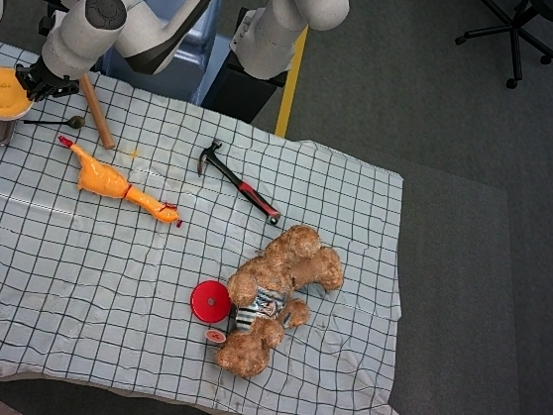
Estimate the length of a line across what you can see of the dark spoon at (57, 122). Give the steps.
Real span: about 13.6 cm
Edge pixels: (23, 122), (84, 122)
Apparent span = 84 - 23 = 61 px
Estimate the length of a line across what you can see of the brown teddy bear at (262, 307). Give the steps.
Real span: about 31.9 cm
Edge pixels: (218, 355), (321, 243)
Apparent span = sqrt((321 - 218)^2 + (355 - 243)^2) = 152 px
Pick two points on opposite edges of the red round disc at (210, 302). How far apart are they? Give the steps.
Real span: about 9.5 cm
Edge pixels: (195, 287), (225, 316)
Apparent span = sqrt((225 - 195)^2 + (316 - 287)^2) = 42 px
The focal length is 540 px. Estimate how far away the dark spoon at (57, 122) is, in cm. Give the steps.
Distance = focal length * real span / apparent span = 540 * 13.6 / 61 = 120.4 cm
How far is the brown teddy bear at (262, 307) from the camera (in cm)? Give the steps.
Distance = focal length * real span / apparent span = 540 * 31.9 / 152 = 113.3 cm
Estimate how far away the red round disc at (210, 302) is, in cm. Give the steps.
Distance = focal length * real span / apparent span = 540 * 9.5 / 42 = 122.1 cm
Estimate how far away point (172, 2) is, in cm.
145.8
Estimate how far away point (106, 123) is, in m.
1.28
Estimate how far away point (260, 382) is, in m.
1.20
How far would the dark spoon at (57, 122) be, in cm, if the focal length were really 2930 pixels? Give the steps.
Distance = focal length * real span / apparent span = 2930 * 13.6 / 61 = 653.2 cm
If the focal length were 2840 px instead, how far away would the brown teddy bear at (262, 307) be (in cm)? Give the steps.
Distance = focal length * real span / apparent span = 2840 * 31.9 / 152 = 596.0 cm
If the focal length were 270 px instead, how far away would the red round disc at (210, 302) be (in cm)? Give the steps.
Distance = focal length * real span / apparent span = 270 * 9.5 / 42 = 61.1 cm
